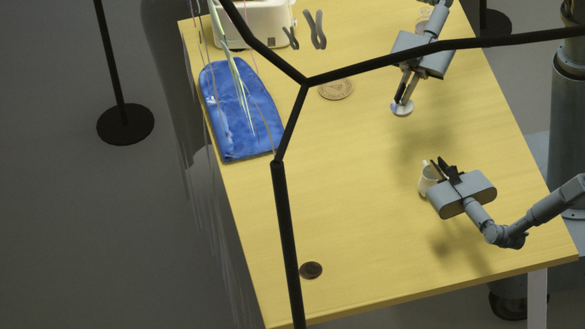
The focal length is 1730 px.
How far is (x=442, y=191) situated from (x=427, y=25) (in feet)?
1.519

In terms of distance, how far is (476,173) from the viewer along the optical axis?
14.193 ft

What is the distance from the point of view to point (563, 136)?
4.778 m

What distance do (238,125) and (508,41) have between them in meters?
1.679

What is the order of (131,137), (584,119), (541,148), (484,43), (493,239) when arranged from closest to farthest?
(484,43), (493,239), (584,119), (541,148), (131,137)

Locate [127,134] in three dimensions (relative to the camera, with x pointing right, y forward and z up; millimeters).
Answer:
(-555, 5842, 102)

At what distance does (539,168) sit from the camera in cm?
509.2

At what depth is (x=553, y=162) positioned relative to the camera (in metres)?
4.889

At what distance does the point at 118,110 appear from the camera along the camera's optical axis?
592.6 centimetres

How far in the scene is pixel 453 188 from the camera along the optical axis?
14.081ft

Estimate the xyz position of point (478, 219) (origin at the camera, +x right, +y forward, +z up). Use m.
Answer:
(0.450, 4.204, -0.133)

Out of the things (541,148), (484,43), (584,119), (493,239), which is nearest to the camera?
(484,43)

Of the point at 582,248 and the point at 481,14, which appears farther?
the point at 481,14

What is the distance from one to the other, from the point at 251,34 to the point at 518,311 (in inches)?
79.80

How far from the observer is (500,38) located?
3121 millimetres

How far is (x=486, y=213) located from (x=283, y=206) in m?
1.130

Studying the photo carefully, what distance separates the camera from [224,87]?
4.813 m

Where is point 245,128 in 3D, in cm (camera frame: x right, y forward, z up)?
(-12.7, 469.9, 9.8)

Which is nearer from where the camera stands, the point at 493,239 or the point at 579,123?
the point at 493,239

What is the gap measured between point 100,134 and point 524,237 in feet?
6.781

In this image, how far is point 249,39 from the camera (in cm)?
330.4

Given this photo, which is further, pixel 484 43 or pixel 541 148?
pixel 541 148

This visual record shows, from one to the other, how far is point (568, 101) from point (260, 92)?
0.842m
